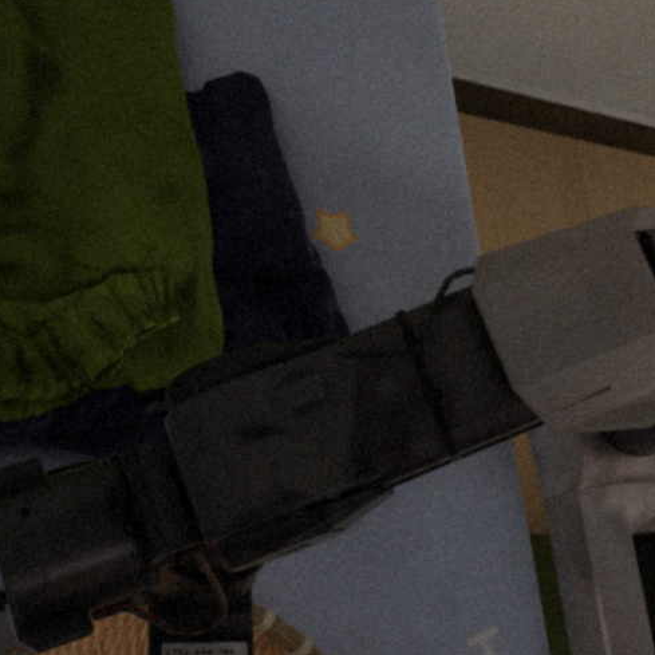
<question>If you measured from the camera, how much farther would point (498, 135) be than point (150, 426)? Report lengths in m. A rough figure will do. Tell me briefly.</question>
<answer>The difference in camera distance, point (498, 135) minus point (150, 426), is 0.93 m.</answer>
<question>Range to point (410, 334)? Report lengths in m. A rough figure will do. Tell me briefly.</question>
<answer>The range from the camera to point (410, 334) is 0.41 m.</answer>
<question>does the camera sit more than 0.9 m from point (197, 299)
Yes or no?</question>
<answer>No.</answer>
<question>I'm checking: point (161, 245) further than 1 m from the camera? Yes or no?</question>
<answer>No.</answer>
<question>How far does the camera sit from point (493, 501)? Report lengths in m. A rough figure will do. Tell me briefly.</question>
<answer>The estimated depth of point (493, 501) from the camera is 0.85 m.</answer>
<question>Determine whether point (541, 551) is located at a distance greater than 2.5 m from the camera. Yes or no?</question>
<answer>No.</answer>
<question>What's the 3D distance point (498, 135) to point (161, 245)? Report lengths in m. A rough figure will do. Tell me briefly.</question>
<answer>The distance from point (498, 135) to point (161, 245) is 1.02 m.</answer>
